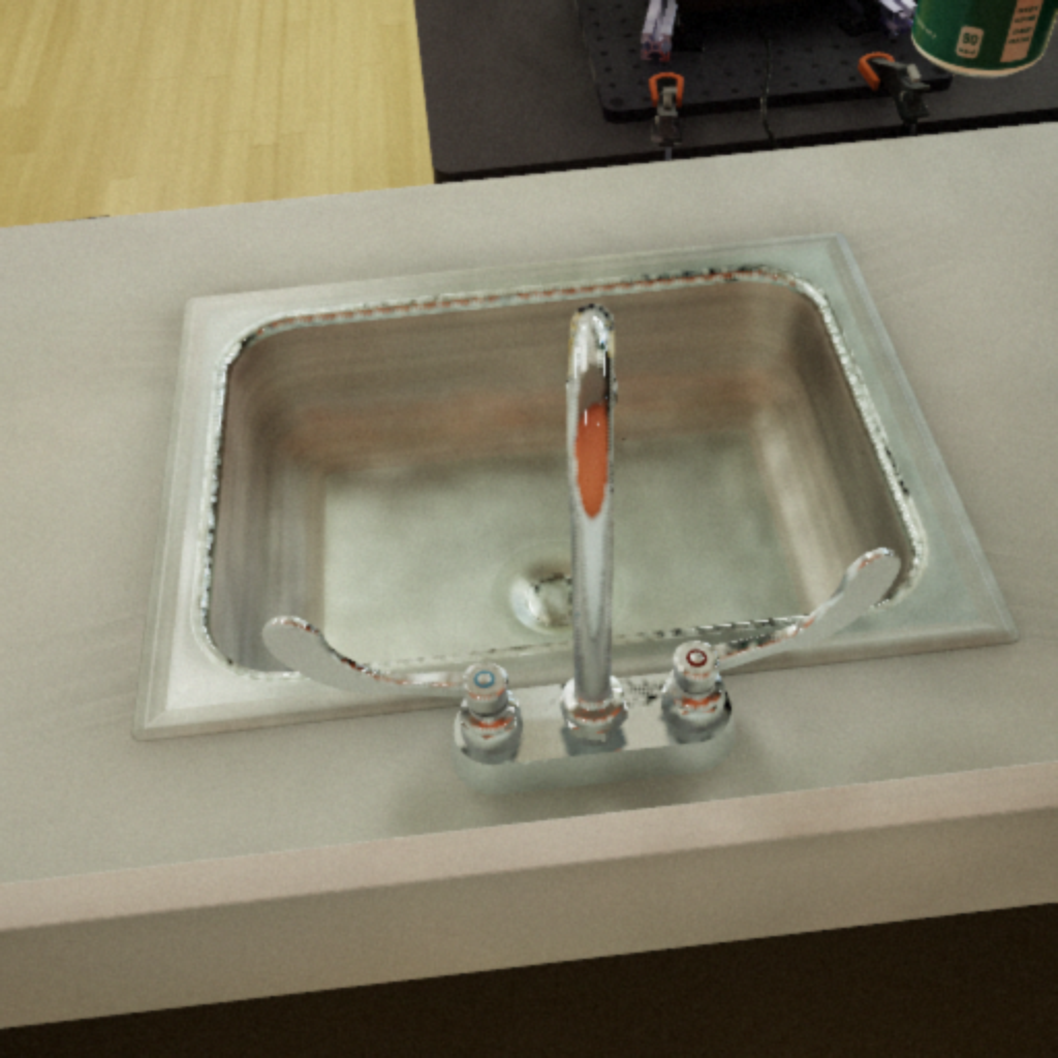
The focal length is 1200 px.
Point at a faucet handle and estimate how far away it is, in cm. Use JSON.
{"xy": [705, 666], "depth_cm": 57.9}
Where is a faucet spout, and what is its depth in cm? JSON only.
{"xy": [589, 323], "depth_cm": 47.1}
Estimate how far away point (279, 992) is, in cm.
55.5
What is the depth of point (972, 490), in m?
0.727
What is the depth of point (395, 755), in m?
0.631
